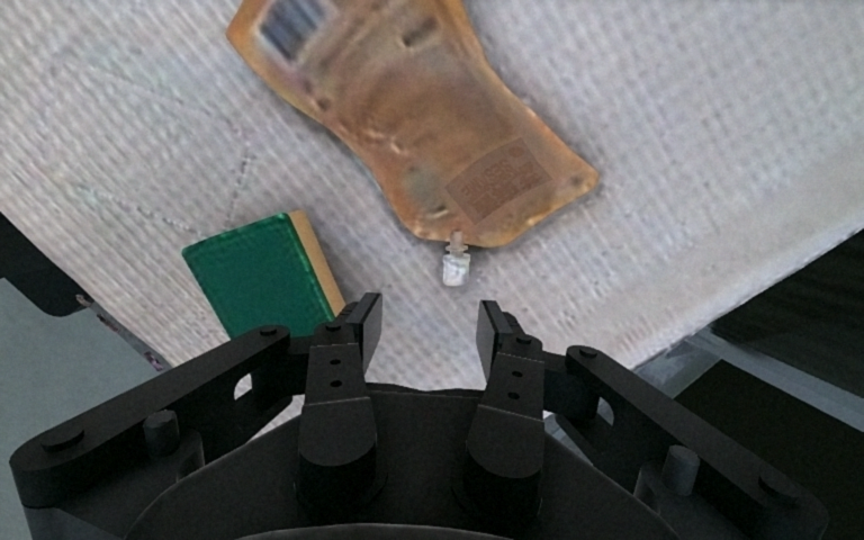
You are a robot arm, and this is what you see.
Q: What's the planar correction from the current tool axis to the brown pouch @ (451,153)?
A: It's 0.01 meters right and 0.08 meters up in the gripper's frame.
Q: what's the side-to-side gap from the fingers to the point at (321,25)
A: Looks like 0.05 meters left.
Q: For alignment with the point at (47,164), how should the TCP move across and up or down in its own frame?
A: The sideways and vertical offset from the gripper's axis to the point at (47,164) is 0.24 meters left and 0.07 meters up.
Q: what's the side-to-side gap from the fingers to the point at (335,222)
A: Looks like 0.06 meters left.
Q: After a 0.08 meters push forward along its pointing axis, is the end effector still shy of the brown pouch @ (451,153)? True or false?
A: false
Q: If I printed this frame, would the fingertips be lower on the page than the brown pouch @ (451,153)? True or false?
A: True.
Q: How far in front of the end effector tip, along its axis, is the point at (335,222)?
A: Roughly 0.08 meters.
